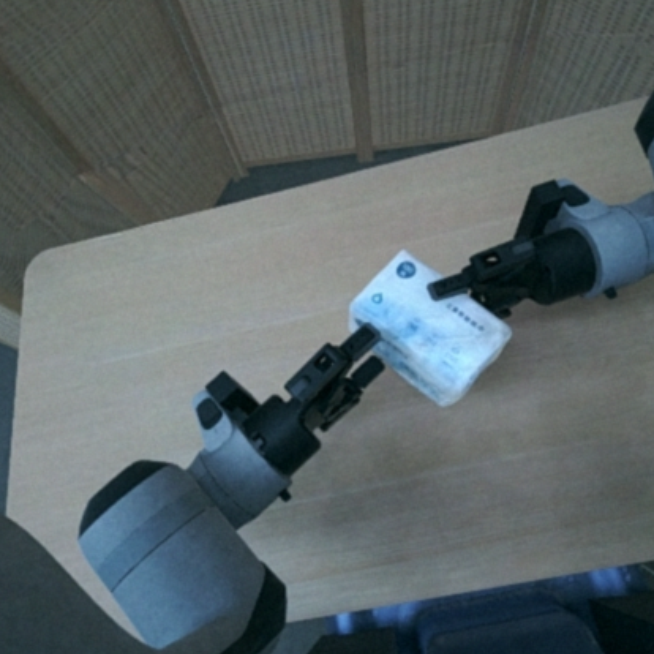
how far away is the white tissue packet located at (465, 338) from the camera in this shot
[A] 439 millimetres
[B] 954 millimetres
=> A
Point (316, 316) vs point (300, 572): is the first one nearer the camera?
[A] Yes
[B] No
=> B
Tell me which of point (315, 588) and point (67, 367) is more distant from the lens.
[A] point (67, 367)
[B] point (315, 588)
=> A
Point (613, 514) and the white tissue packet located at (465, 338): distance?
[A] 1236 millimetres
[B] 2388 millimetres
[C] 331 millimetres
[D] 639 millimetres
=> C
what depth is point (501, 397) at
[A] 629 millimetres
[B] 388 millimetres
=> A
How far into the scene is point (613, 514), counting from the camera?
[A] 849 millimetres
[B] 547 millimetres
[C] 353 millimetres
[D] 1317 millimetres
=> B
From this vantage point, how far off is point (378, 580)?
[A] 556 millimetres
[B] 340 millimetres
=> A
